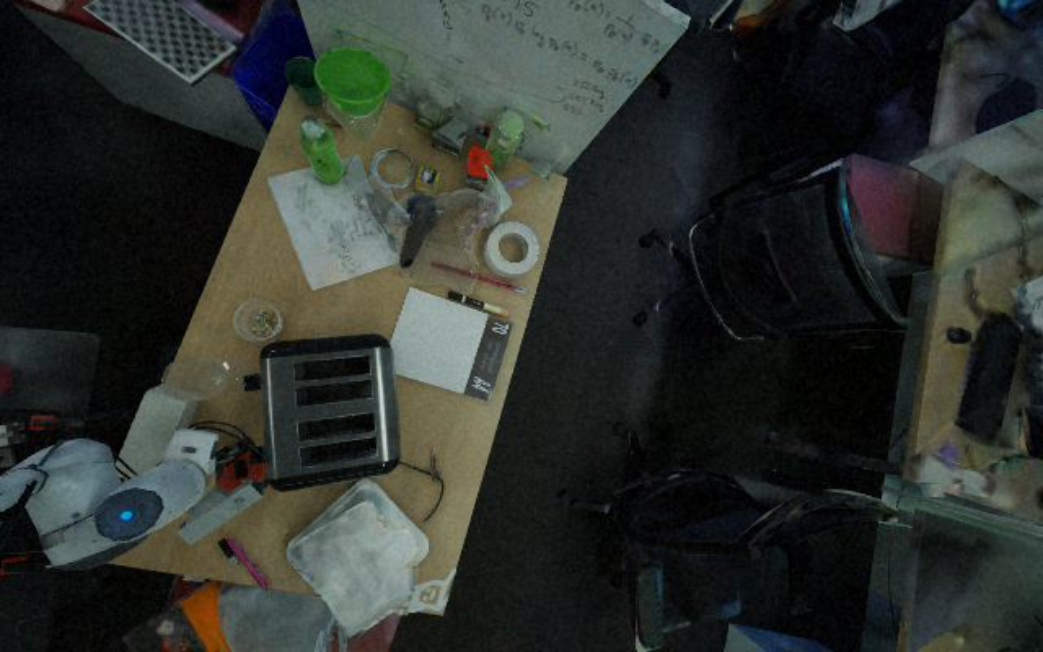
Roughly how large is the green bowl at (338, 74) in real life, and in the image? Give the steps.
Physical size: about 15.2 cm
Opposite edges: (326, 52), (379, 105)
Size in the image = sqrt((379 - 326)^2 + (105 - 52)^2) = 75 px
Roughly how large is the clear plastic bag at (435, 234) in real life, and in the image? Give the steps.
Physical size: about 24.0 cm
Opposite edges: (424, 284), (445, 192)
Size in the image = sqrt((445 - 424)^2 + (284 - 192)^2) = 94 px
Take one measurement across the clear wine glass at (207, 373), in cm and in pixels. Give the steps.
Physical size: about 7.5 cm
Opposite edges: (207, 357), (207, 399)
Size in the image = 399 - 357 = 42 px
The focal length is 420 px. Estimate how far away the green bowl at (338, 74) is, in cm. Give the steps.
Distance from the camera = focal length * physical size / size in the image = 420 * 15.2 / 75 = 85.1 cm
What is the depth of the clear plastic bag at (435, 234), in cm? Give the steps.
Distance from the camera = focal length * physical size / size in the image = 420 * 24.0 / 94 = 107.2 cm
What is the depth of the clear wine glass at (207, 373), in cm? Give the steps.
Distance from the camera = focal length * physical size / size in the image = 420 * 7.5 / 42 = 75.0 cm
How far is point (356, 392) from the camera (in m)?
0.923
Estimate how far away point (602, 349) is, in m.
1.980
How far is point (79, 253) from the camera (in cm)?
148.7
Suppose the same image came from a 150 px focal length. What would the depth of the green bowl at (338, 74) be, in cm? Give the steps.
Distance from the camera = focal length * physical size / size in the image = 150 * 15.2 / 75 = 30.4 cm
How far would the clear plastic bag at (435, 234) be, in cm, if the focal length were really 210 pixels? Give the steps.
Distance from the camera = focal length * physical size / size in the image = 210 * 24.0 / 94 = 53.6 cm
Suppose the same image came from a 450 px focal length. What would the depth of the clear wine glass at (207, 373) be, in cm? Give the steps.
Distance from the camera = focal length * physical size / size in the image = 450 * 7.5 / 42 = 80.4 cm
